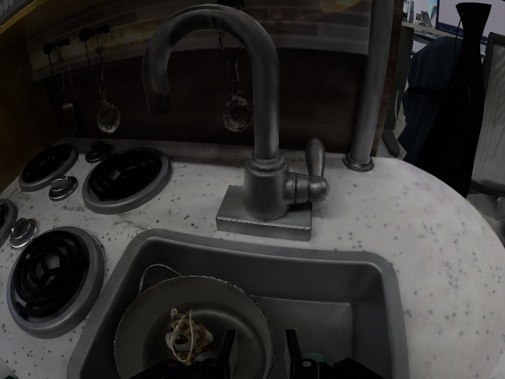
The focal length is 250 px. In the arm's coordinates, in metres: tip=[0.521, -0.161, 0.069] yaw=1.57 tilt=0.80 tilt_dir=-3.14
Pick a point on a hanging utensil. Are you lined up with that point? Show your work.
Hanging utensil: at (239, 115)
Going straight down, the gripper lands at: (262, 359)
Error right in the image ≈ -0.025 m
Error up in the image ≈ 0.221 m
Image right, in the arm's axes = (cos(yaw), sin(yaw)) = (cos(1.57), sin(1.57)) = (0.001, 1.000)
Image up, in the arm's axes = (-sin(yaw), cos(yaw)) = (-1.000, 0.001)
Move = error right * image right + error up * image up = -0.025 * (0.001, 1.000) + 0.221 * (-1.000, 0.001) = (-0.221, -0.025) m
Goal = tip + move = (0.521, -0.161) + (-0.221, -0.025) = (0.300, -0.186) m
Distance to move = sqrt((-0.221)^2 + (-0.025)^2) = 0.222 m
Lined up (within 0.02 m)? 0.222 >= 0.02, so no
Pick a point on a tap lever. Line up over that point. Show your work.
Tap lever: at (311, 186)
Going straight down, the gripper lands at: (262, 359)
Error right in the image ≈ 0.044 m
Error up in the image ≈ 0.119 m
Image right, in the arm's axes = (cos(yaw), sin(yaw)) = (cos(1.57), sin(1.57)) = (0.001, 1.000)
Image up, in the arm's axes = (-sin(yaw), cos(yaw)) = (-1.000, 0.001)
Move = error right * image right + error up * image up = 0.044 * (0.001, 1.000) + 0.119 * (-1.000, 0.001) = (-0.119, 0.044) m
Goal = tip + move = (0.521, -0.161) + (-0.119, 0.044) = (0.402, -0.117) m
Distance to move = sqrt((-0.119)^2 + 0.044^2) = 0.127 m
Lined up to begin with (within 0.02 m)? 0.127 >= 0.02, so no
